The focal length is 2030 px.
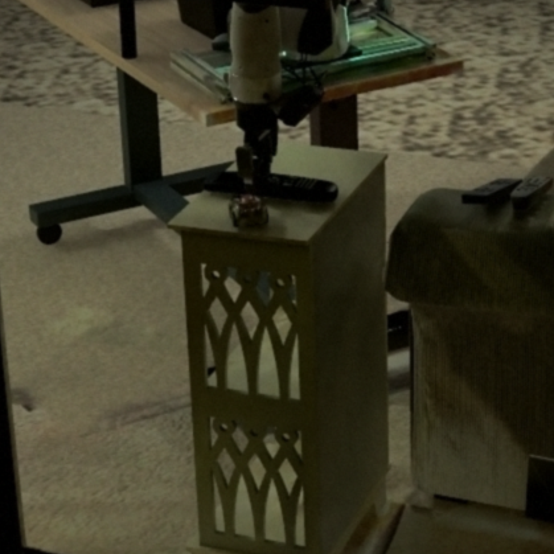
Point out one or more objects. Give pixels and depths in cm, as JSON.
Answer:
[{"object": "cream side table", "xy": [315, 389], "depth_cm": 355.1}, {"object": "dark grey remote control", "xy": [475, 197], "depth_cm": 362.9}, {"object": "toy car", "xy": [251, 210], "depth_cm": 346.7}]

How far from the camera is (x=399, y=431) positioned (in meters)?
4.326

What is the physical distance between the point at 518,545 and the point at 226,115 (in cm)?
102.5

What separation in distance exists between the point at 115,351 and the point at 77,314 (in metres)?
0.234

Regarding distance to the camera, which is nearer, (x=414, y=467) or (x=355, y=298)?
(x=355, y=298)

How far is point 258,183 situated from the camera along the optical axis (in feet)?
11.752

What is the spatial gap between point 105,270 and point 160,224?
0.313m

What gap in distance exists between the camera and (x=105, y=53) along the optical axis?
446.6 centimetres

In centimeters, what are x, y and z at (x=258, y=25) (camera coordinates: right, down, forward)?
(-3.1, -42.4, 343.3)

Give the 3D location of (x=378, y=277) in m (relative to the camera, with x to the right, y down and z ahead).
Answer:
(0.191, 0.000, 3.812)

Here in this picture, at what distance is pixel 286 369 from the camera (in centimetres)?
355.2

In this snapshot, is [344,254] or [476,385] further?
[476,385]

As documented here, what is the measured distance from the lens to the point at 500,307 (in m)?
3.618

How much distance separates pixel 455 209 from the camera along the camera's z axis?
370.3 centimetres

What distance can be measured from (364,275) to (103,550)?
2.498 ft

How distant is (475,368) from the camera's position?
12.756 ft

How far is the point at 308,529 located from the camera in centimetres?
367.3

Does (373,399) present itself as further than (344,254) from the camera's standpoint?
Yes
